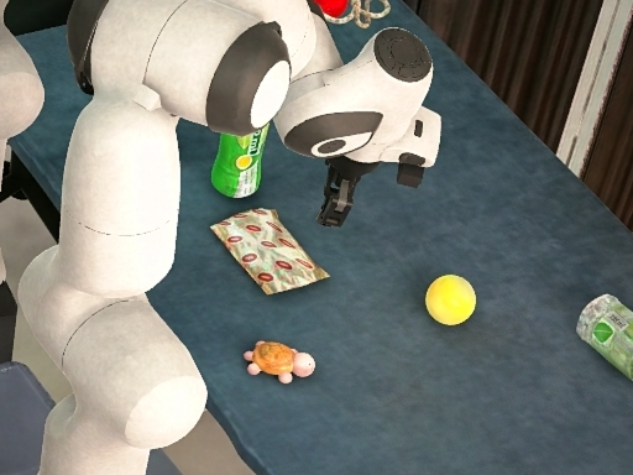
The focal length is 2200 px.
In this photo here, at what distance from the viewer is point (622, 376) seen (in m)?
2.81

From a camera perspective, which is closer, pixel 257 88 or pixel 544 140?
pixel 257 88

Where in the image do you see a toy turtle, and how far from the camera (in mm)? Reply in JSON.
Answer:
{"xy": [282, 354], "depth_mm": 2693}

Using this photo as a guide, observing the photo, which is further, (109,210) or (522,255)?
(522,255)

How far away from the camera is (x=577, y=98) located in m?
3.26

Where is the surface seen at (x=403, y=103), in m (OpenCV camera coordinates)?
(0.095, -0.146, 2.394)

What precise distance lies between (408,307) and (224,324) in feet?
0.82

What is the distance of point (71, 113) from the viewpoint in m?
3.04

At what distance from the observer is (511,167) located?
10.206 feet

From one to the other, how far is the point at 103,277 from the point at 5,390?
0.56 meters

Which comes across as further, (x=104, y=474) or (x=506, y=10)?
(x=506, y=10)

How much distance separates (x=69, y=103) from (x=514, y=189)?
2.071 feet

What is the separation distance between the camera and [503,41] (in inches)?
131.42

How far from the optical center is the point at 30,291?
7.219 feet

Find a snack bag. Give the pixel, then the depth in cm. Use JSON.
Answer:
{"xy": [265, 236], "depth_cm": 286.1}

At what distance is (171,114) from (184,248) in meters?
0.81

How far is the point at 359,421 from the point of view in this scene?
2665mm

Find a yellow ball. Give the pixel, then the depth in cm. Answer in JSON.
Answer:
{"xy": [451, 306], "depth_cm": 278.7}

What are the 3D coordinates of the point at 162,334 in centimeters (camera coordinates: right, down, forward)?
(-15.0, 9.4, 214.2)

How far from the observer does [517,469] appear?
8.683ft
